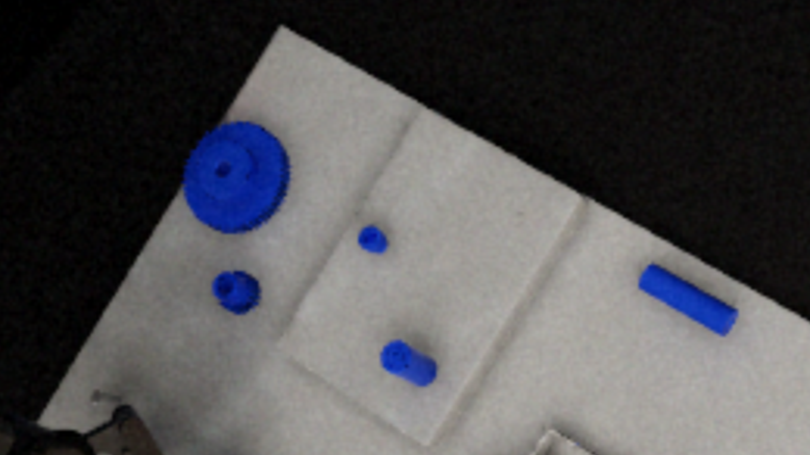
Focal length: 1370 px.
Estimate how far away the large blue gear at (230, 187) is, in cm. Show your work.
Physical span ≈ 6.2 cm
Edges: (207, 224), (269, 130)
Apparent span = √((269 - 207)² + (224 - 130)²) = 113 px
Depth = focal length × physical span / apparent span = 1370 × 6.2 / 113 = 75.2 cm
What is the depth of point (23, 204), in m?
0.82
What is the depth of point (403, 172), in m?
0.73
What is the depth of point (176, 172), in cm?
79.2
